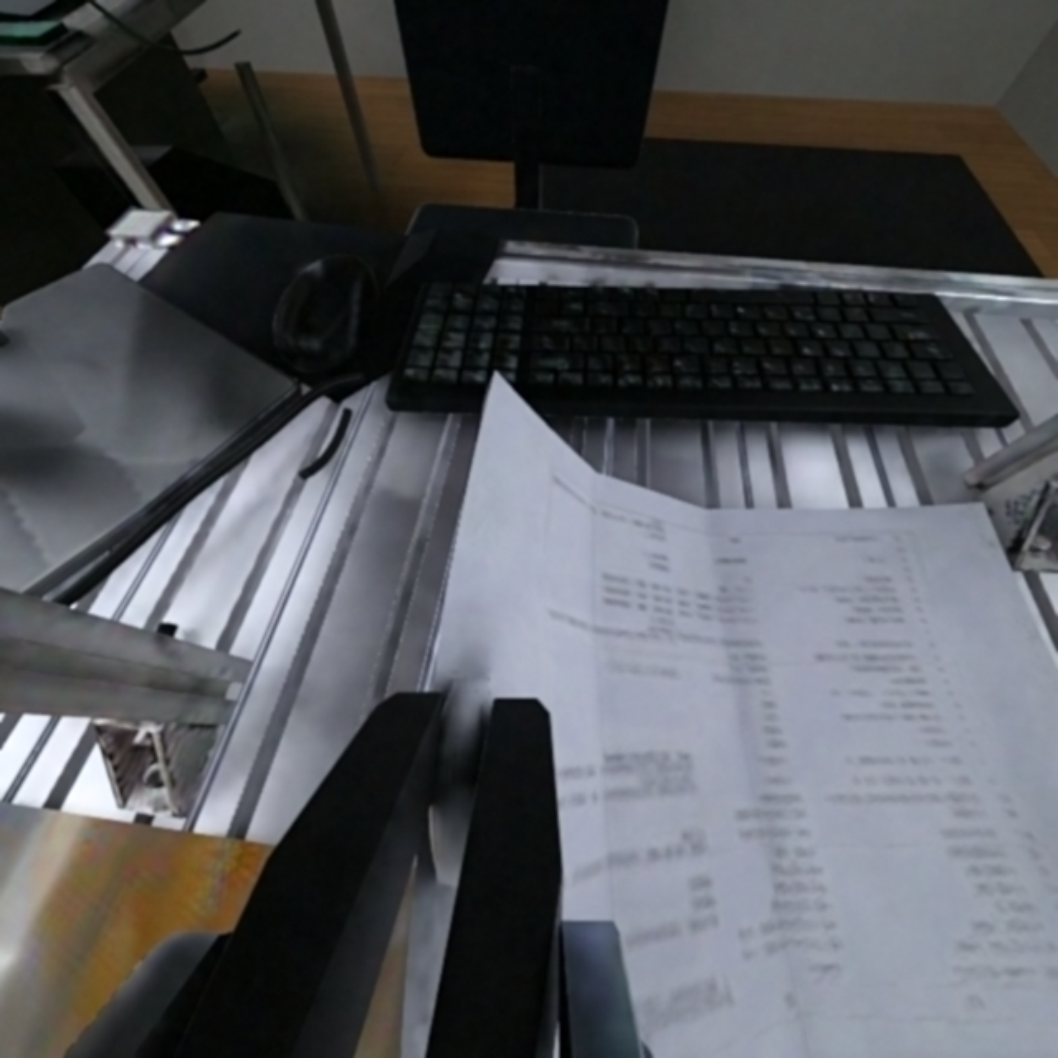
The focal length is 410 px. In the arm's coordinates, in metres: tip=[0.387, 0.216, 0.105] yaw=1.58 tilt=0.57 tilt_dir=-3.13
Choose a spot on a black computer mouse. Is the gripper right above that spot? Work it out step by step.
Black computer mouse: pixel (347, 288)
Where the gripper would land: (502, 735)
Error right in the picture ≈ -0.108 m
Error up in the picture ≈ 0.266 m
Picture right, in the arm's axes = (cos(yaw), sin(yaw)) = (cos(1.58), sin(1.58)) = (-0.009, 1.000)
Picture up, in the arm's axes = (-sin(yaw), cos(yaw)) = (-1.000, -0.009)
Move = error right × picture right + error up × picture up = -0.108 × (-0.009, 1.000) + 0.266 × (-1.000, -0.009) = (-0.265, -0.110) m
Target = tip + move = (0.387, 0.216) + (-0.265, -0.110) = (0.122, 0.106) m
Length of the move = √((-0.265)² + (-0.110)²) = 0.287 m
Lined up (within 0.02 m)? 0.287 ≥ 0.02, so no
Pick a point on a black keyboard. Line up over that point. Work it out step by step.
Black keyboard: pixel (769, 329)
Where the gripper would land: (502, 735)
Error right in the picture ≈ 0.171 m
Error up in the picture ≈ 0.238 m
Picture right, in the arm's axes = (cos(yaw), sin(yaw)) = (cos(1.58), sin(1.58)) = (-0.009, 1.000)
Picture up, in the arm's axes = (-sin(yaw), cos(yaw)) = (-1.000, -0.009)
Move = error right × picture right + error up × picture up = 0.171 × (-0.009, 1.000) + 0.238 × (-1.000, -0.009) = (-0.240, 0.169) m
Target = tip + move = (0.387, 0.216) + (-0.240, 0.169) = (0.147, 0.385) m
Length of the move = √((-0.240)² + 0.169²) = 0.294 m
Lined up before moving (within 0.02 m)? 0.294 ≥ 0.02, so no
